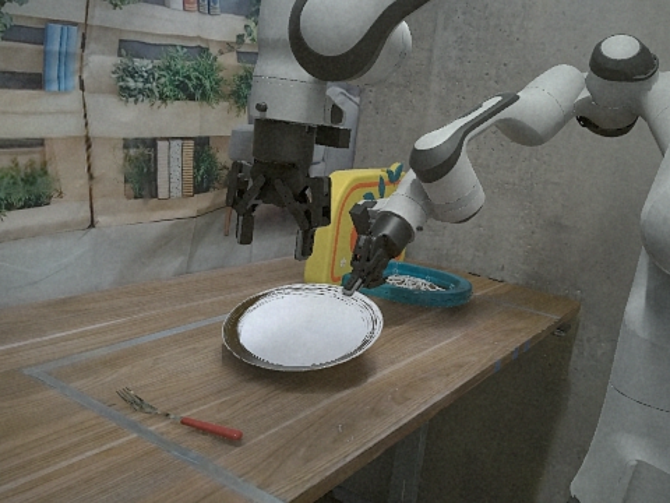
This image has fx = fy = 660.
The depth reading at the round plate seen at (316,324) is 109.9cm.
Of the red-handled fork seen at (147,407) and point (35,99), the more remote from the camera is point (35,99).
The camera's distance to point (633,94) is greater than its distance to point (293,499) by 50.9cm.
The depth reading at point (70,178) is 127.1cm.
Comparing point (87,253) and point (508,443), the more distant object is point (508,443).
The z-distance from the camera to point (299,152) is 77.3cm.
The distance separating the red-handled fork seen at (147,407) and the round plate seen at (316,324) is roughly 32.1cm.
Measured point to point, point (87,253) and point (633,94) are 110.1cm apart.
